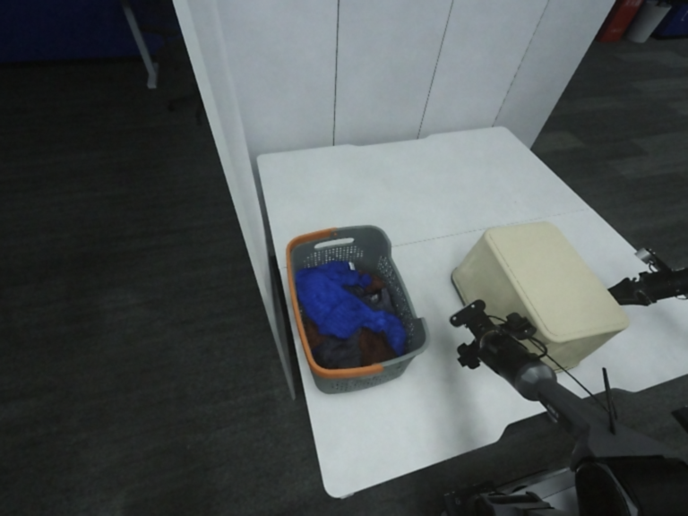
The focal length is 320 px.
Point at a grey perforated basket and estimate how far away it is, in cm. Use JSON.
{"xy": [375, 238], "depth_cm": 87.9}
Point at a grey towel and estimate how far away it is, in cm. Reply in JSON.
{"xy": [372, 302], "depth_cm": 86.2}
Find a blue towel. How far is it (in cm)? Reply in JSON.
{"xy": [322, 301], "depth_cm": 83.6}
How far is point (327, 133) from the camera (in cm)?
140.1
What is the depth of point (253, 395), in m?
1.469
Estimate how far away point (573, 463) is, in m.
0.336
